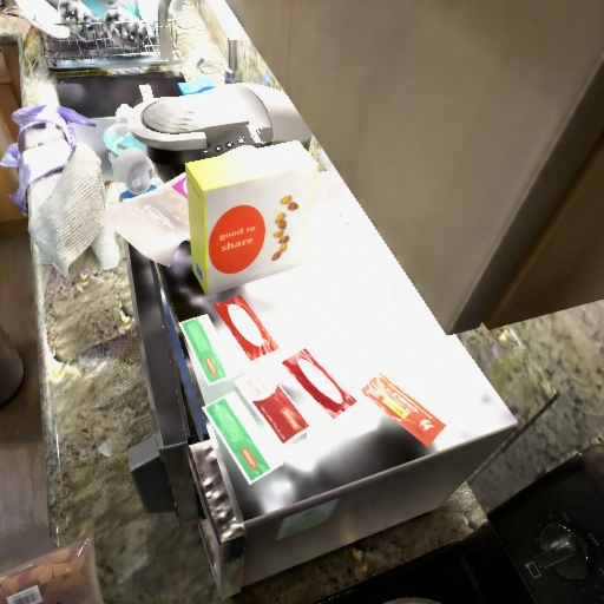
Compared with the dish rack near [106, 58], is the sachet near [275, 401] farther from the camera?
No
Compared with the white towel near [59, 248], is the point at [352, 66] farther from the camera?
No
Compared with the point at [59, 287], is the point at [366, 499] farther from the camera?
No
